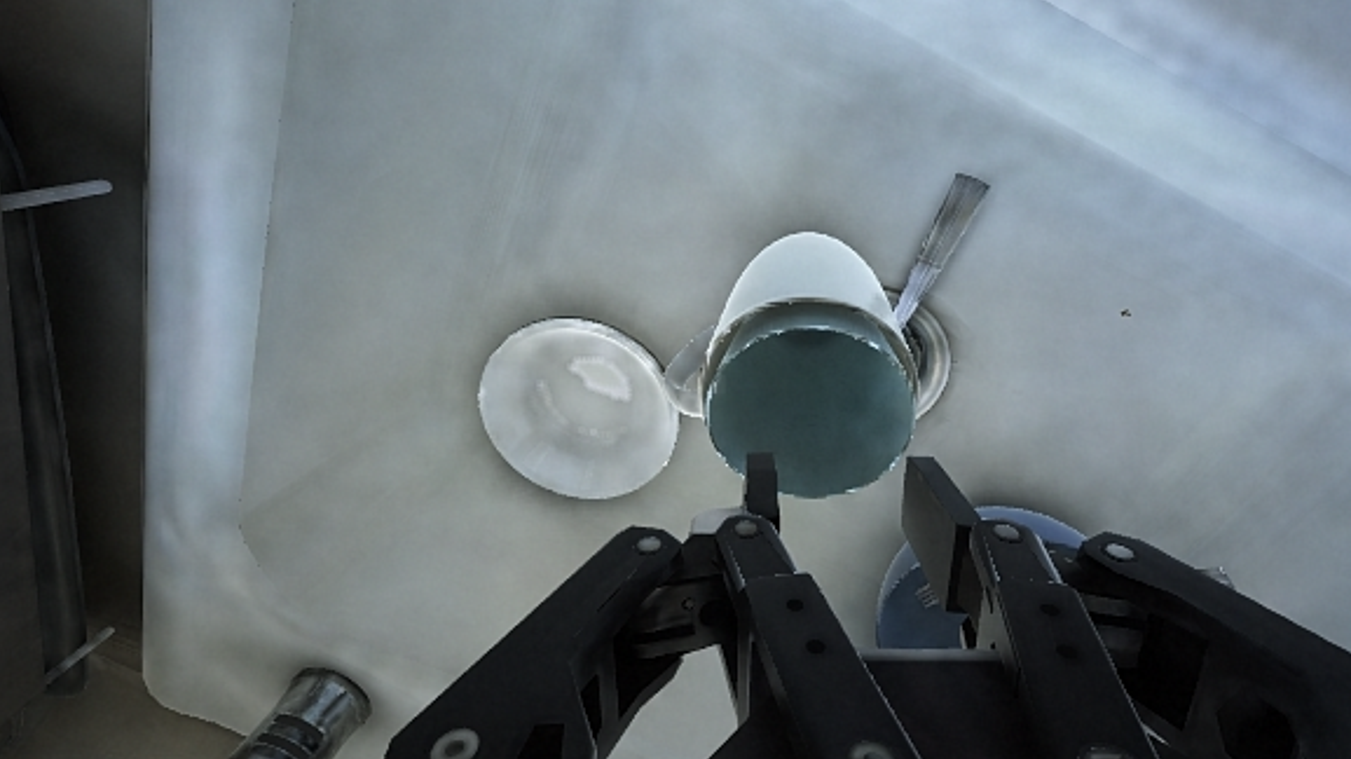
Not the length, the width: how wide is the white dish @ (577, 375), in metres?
0.137 metres, roughly.

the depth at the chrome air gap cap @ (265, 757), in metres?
Roughly 0.293 metres from the viewpoint.

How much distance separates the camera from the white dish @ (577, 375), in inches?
It's roughly 17.5 inches from the lens.

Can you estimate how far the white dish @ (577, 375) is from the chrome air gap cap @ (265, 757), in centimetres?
Best guess: 25.7 centimetres.

